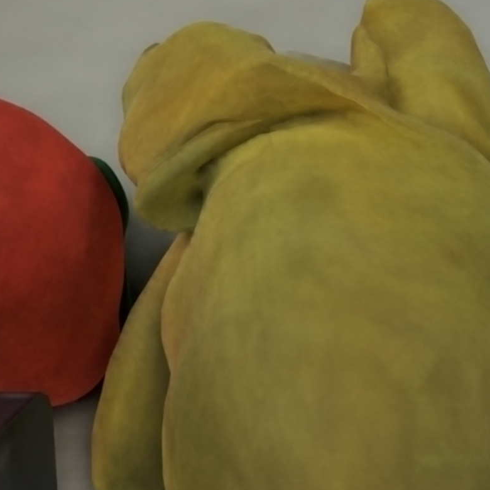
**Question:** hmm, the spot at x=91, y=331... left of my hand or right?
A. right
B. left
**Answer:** B

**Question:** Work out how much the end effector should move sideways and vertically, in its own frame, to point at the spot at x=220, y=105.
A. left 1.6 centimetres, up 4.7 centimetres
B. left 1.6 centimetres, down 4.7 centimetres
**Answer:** A

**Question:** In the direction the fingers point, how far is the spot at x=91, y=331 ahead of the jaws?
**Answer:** 2.1 centimetres.

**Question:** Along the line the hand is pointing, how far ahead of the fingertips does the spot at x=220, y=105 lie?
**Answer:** 0.8 centimetres.

